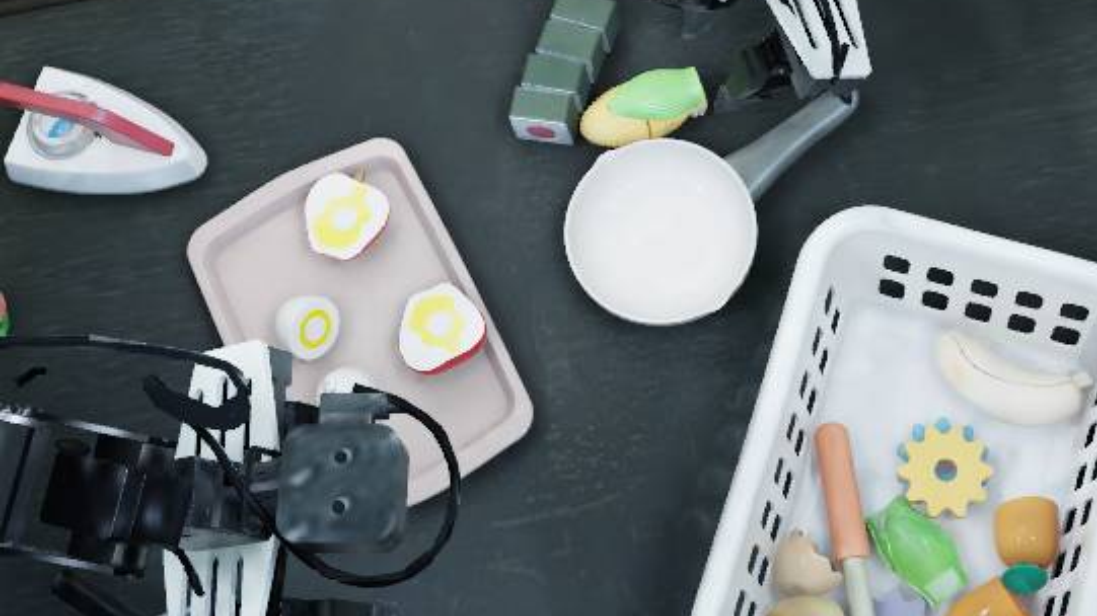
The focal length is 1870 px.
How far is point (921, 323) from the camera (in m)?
1.104
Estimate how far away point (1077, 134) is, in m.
1.148
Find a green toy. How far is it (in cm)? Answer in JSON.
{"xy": [927, 562], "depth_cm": 105.1}
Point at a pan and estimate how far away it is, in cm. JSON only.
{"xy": [662, 244], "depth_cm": 114.3}
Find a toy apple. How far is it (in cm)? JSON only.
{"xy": [434, 341], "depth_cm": 110.7}
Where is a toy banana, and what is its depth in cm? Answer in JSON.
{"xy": [1045, 406], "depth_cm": 105.1}
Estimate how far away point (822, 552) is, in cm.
106.4
